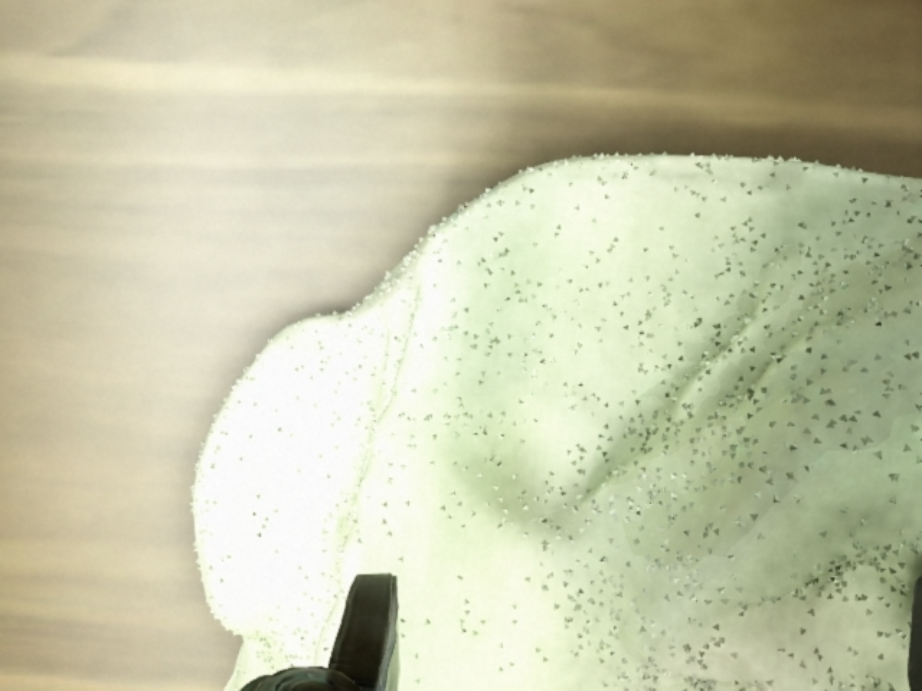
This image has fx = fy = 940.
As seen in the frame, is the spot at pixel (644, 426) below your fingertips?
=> No.
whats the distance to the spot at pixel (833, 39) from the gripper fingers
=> About 150 millimeters straight-line.
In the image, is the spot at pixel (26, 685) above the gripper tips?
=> No.
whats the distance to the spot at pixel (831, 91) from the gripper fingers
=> About 142 millimeters straight-line.
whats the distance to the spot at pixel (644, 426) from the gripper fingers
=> About 45 millimeters straight-line.
